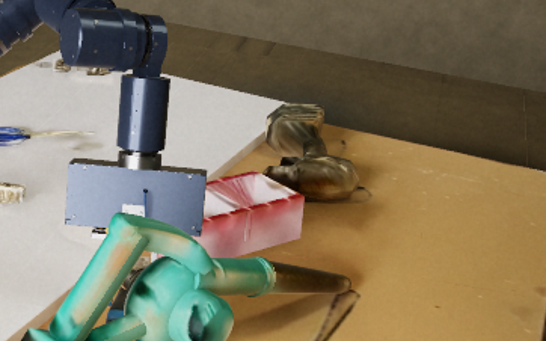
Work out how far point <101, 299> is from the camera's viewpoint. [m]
1.04 m
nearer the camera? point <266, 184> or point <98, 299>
Point <98, 299>
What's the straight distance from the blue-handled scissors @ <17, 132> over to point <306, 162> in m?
0.47 m
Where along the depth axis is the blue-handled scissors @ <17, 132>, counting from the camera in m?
1.75 m
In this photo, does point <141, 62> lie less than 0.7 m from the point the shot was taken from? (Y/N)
N
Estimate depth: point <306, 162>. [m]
1.67 m
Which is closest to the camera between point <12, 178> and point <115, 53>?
Point <115, 53>
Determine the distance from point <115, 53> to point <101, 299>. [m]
0.30 m
